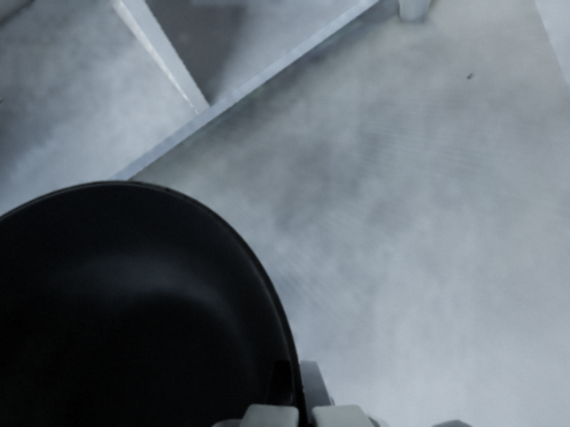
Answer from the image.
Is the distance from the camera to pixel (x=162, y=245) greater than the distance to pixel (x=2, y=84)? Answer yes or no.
No
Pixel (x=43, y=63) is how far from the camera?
Approx. 269 mm
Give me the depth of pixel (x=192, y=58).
Approx. 226 mm
